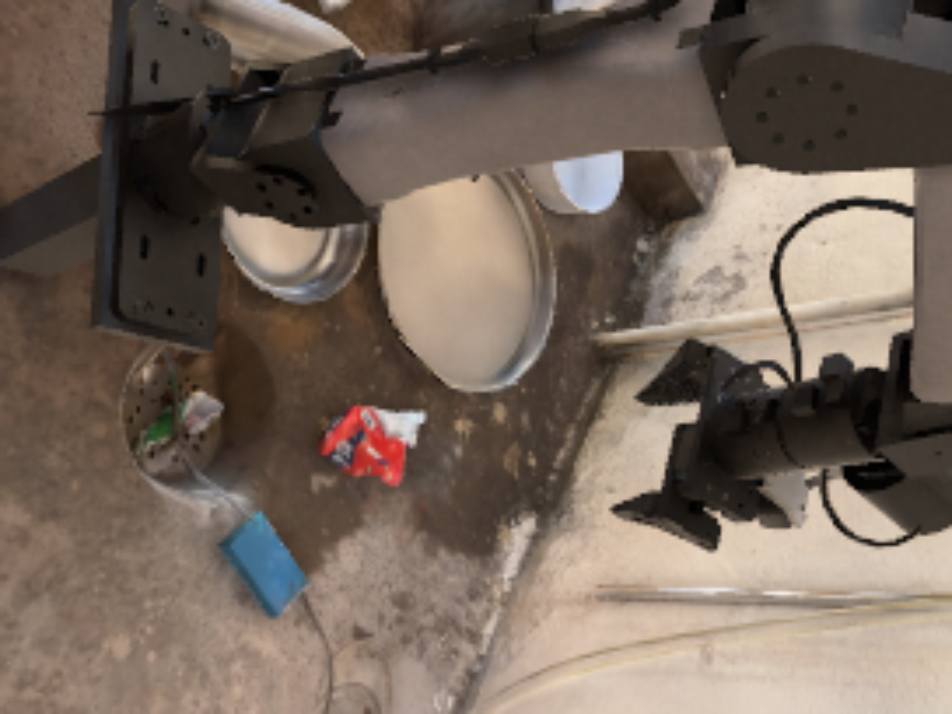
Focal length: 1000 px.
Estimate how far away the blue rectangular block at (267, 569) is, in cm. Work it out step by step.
Actual size: about 8.8 cm
Endpoints: (236, 525), (290, 602)
Apparent size = sqrt((290 - 236)^2 + (602 - 525)^2) = 94 px
Depth = focal length * actual size / apparent size = 1000 * 8.8 / 94 = 93.6 cm
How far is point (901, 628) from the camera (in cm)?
83.8
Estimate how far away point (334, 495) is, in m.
0.98
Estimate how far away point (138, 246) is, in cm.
58.6
